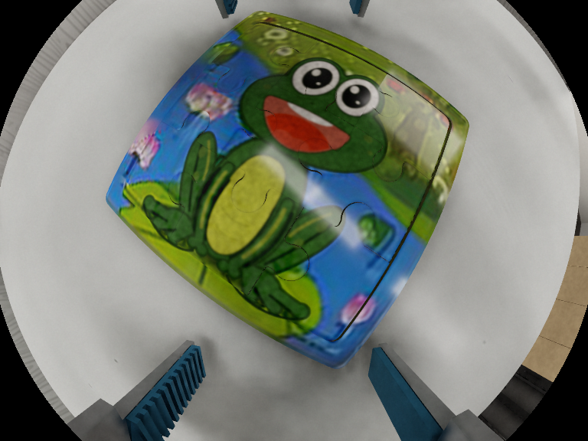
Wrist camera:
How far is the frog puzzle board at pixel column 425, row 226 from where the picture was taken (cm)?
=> 8.0 centimetres
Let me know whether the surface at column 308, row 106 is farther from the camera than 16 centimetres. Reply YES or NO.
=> NO
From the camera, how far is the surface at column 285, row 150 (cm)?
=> 8.1 centimetres
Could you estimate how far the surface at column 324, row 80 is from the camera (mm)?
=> 83 millimetres
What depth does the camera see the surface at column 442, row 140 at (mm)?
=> 81 millimetres
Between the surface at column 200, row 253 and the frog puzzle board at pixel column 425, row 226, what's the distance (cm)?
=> 9.6 centimetres
